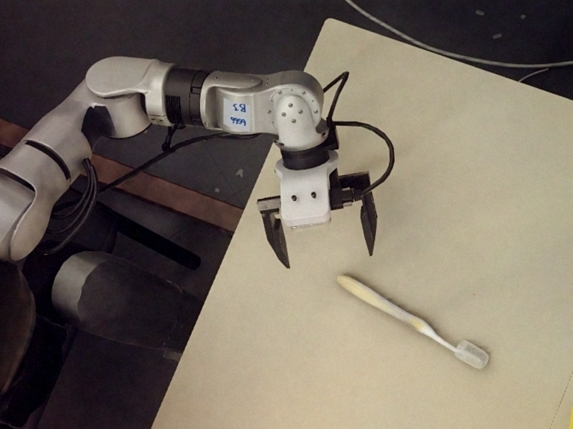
How far away does the toothbrush at x=345, y=283 sit from the point where this was shot, in metres?
Answer:
Somewhere near 2.00 m.
which is nearer, the spot at x=19, y=106 or the spot at x=164, y=309
Answer:
I'd say the spot at x=164, y=309.
is the camera less than 4 m away from the spot at x=295, y=266
Write 1 for yes and 0 for no.
Answer:
1
Is it the case that the spot at x=129, y=132 lies farther from the camera than the spot at x=27, y=265? Write 1 for yes and 0 for no.
Answer:
0
Is the separation between the spot at x=417, y=138 and the camera under 3.7 m? Write 1 for yes and 0 for no.
Answer:
1
distance from camera to the spot at x=351, y=251, in metres?
Answer:
I'd estimate 2.02 m.
